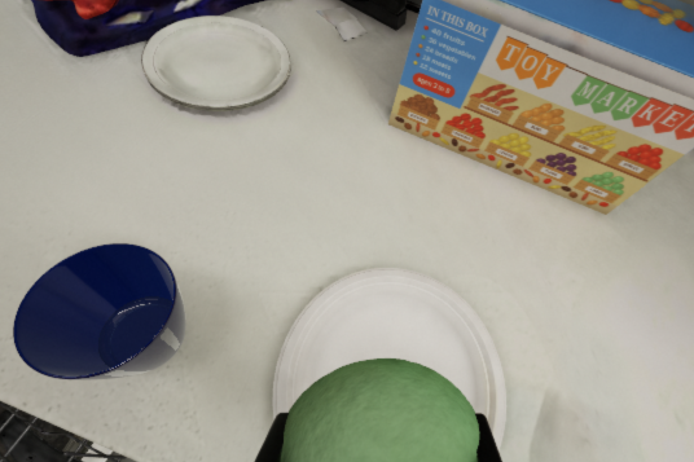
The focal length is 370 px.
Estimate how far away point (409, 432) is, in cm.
9.3
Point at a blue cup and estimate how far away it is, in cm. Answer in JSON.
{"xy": [71, 307], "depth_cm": 23.7}
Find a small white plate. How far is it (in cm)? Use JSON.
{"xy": [181, 55], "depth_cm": 43.0}
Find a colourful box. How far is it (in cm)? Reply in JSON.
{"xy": [481, 71], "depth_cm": 34.8}
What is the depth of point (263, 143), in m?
0.394
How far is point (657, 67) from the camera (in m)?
0.297
